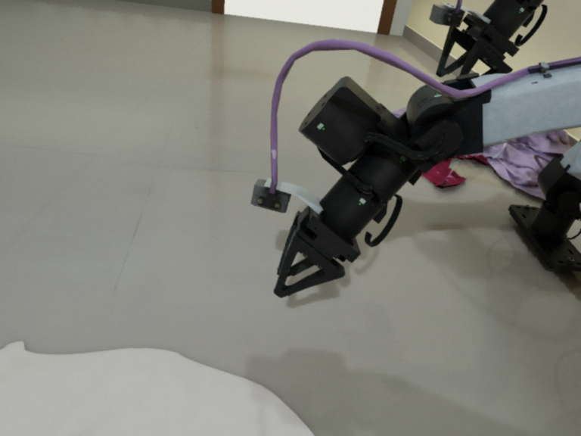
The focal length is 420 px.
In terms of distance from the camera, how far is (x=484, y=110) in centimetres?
38.4

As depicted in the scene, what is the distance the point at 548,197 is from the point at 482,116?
0.489 m

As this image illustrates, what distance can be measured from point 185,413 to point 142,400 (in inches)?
2.15

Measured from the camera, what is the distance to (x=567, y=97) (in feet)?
1.228

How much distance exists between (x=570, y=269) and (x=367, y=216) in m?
0.536

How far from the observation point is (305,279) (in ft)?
1.534

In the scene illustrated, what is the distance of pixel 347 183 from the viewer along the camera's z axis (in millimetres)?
452

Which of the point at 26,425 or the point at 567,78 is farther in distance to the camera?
the point at 26,425

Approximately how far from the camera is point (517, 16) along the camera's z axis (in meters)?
0.635

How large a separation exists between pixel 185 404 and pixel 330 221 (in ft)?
0.896

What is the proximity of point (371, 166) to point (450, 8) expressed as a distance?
379 mm

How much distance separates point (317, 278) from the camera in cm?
45.6

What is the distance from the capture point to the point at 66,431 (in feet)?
1.496

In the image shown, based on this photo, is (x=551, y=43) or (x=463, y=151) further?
(x=551, y=43)

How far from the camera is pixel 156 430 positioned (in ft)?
1.537

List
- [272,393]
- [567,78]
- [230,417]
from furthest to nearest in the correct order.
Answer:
1. [272,393]
2. [230,417]
3. [567,78]

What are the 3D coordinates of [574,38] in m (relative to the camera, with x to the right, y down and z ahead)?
(0.838, -0.528, 1.252)

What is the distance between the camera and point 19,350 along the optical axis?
0.533 m

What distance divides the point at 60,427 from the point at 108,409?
4.9 centimetres

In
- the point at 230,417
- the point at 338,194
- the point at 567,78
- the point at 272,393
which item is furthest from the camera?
the point at 272,393

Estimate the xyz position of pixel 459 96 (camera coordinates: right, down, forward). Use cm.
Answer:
(14.0, -10.1, 35.1)

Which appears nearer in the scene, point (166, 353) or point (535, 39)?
point (166, 353)

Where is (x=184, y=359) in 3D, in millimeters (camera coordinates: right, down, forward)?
(-137, 184, 549)
